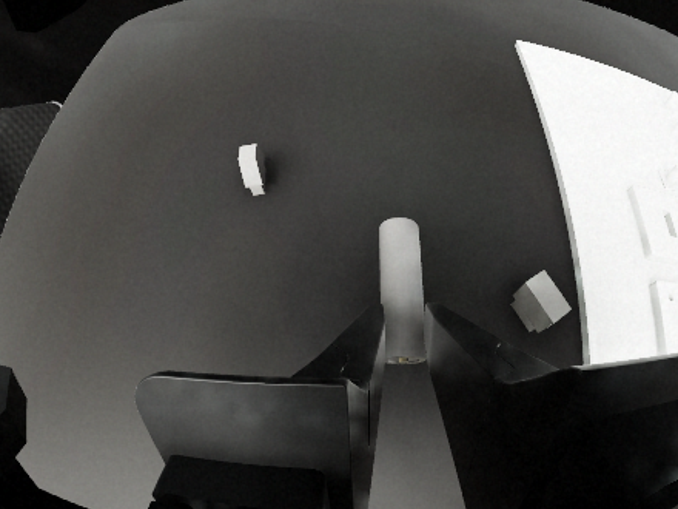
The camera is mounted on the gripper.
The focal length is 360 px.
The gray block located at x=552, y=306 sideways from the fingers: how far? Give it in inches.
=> right by 2.7 in
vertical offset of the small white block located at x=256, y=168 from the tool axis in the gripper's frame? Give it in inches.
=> up by 1.6 in
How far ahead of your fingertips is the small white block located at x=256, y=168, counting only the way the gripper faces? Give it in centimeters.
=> 8.3 cm
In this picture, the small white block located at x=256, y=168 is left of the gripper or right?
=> left
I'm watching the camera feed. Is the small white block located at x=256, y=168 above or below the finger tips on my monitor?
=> above
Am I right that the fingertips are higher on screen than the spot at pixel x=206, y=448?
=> yes
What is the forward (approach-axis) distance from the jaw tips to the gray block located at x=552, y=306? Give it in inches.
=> 0.9 in
